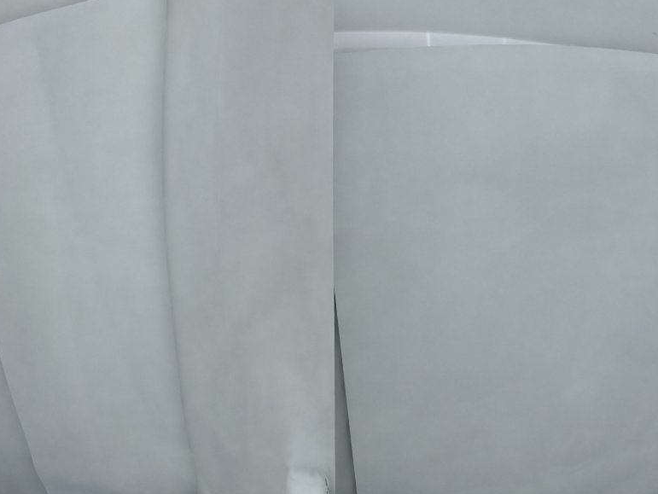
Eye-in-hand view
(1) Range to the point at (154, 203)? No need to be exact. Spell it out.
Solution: Thirteen centimetres
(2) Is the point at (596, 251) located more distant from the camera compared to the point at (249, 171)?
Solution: Yes
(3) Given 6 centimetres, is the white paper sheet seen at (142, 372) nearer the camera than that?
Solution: No
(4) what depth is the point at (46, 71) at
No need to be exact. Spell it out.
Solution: Thirteen centimetres
